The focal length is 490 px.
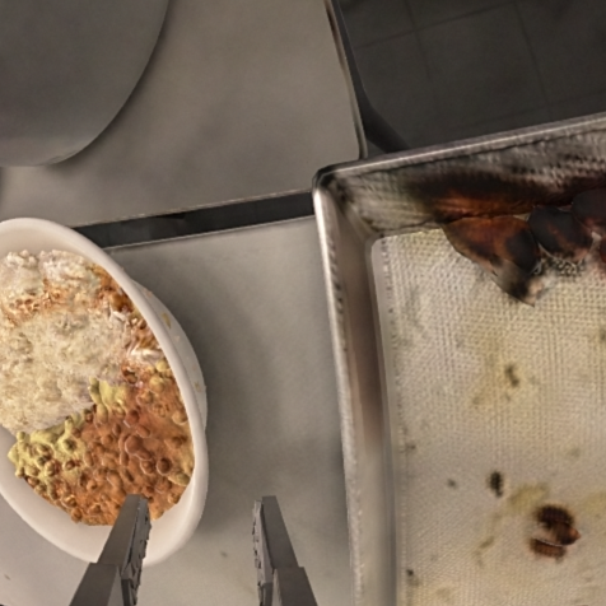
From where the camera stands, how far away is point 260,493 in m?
0.23

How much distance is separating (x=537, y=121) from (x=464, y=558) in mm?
753

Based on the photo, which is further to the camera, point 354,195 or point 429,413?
point 429,413

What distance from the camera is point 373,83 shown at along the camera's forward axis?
818 mm

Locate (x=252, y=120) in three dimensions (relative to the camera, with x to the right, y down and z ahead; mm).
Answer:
(-36, -133, 340)

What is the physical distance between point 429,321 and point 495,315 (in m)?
0.03

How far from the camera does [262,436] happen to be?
0.22 meters

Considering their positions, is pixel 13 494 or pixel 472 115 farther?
pixel 472 115

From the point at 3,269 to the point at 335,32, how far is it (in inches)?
10.51

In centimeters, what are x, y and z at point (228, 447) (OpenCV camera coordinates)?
(-3.3, 7.1, 23.1)

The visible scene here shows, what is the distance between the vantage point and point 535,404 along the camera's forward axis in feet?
0.57

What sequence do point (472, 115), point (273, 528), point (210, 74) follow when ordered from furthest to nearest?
point (472, 115) → point (210, 74) → point (273, 528)

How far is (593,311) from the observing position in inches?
6.30

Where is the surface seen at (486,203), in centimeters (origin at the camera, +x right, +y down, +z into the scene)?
(6.4, -3.1, 16.0)

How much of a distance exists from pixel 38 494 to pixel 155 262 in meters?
0.15

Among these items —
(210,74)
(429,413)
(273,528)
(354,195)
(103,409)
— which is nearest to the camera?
(273,528)

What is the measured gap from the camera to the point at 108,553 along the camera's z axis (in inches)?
4.54

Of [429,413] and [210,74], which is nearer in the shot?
[429,413]

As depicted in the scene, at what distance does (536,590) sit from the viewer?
0.19 meters

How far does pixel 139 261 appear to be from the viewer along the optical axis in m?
0.23

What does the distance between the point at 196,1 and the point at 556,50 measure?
2.199ft

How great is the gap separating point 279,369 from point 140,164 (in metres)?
0.26

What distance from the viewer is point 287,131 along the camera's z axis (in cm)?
33.3
